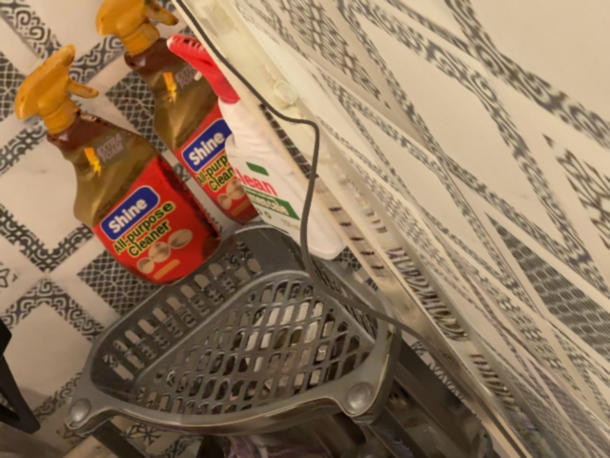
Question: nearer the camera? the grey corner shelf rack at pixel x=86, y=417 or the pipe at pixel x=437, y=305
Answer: The pipe.

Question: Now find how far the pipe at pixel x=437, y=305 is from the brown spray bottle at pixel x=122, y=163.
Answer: 12.6 inches.

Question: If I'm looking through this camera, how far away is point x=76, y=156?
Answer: 44.6 inches.

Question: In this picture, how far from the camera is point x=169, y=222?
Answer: 46.9 inches.

